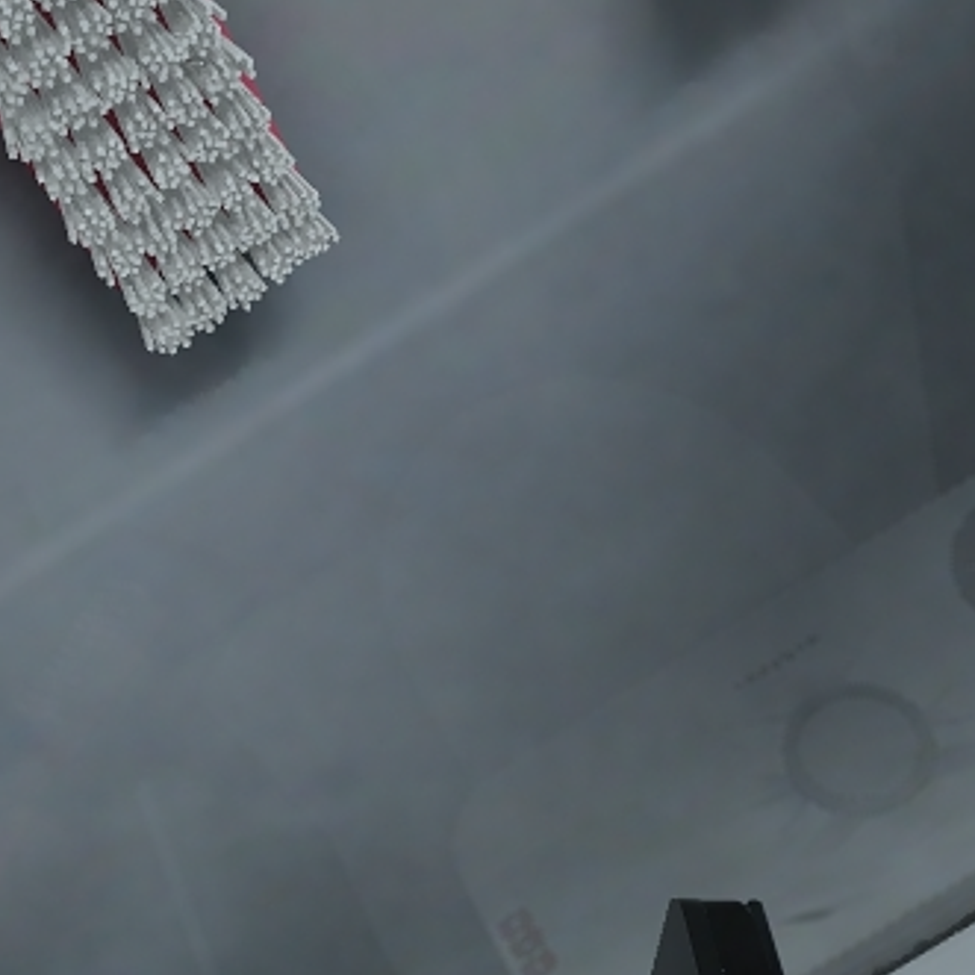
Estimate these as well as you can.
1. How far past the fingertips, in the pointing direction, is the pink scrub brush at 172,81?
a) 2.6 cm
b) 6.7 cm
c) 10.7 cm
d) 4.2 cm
c
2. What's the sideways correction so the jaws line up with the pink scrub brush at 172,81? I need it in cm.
left 1.9 cm
